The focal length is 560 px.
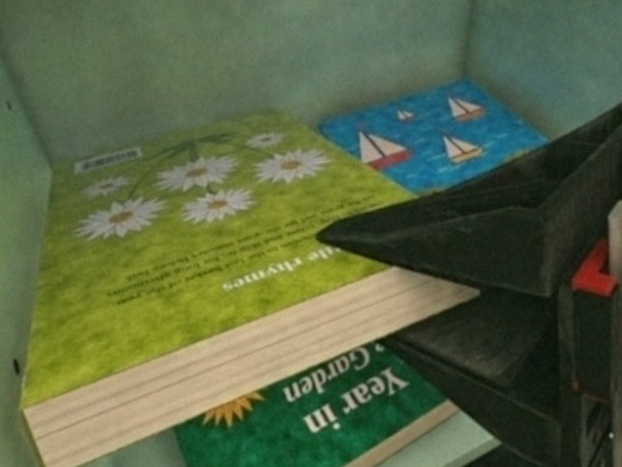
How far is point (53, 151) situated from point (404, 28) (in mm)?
254

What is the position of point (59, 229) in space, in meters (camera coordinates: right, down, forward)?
(-0.099, -0.005, 0.229)

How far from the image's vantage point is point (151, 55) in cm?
33.1

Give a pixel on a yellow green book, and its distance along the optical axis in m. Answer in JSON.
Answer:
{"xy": [167, 267], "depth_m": 0.189}

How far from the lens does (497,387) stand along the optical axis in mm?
159

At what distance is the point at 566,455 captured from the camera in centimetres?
15.3

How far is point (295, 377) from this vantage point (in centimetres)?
29.2

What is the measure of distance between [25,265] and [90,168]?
80 millimetres

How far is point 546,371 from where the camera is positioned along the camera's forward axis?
6.43 inches

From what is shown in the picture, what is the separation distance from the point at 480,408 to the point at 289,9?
0.891 ft

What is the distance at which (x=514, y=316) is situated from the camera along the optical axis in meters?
0.179

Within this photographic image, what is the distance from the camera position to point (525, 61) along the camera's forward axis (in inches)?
14.79

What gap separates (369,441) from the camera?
271mm

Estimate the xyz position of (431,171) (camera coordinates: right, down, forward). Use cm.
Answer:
(7.7, -4.4, 35.4)
